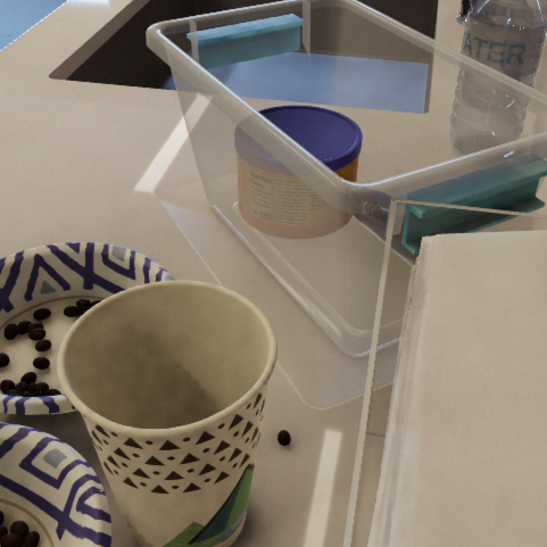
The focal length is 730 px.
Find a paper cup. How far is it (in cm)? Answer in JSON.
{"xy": [176, 494], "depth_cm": 29.7}
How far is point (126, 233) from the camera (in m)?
0.56
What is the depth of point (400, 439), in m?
0.23
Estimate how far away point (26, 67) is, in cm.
80.8
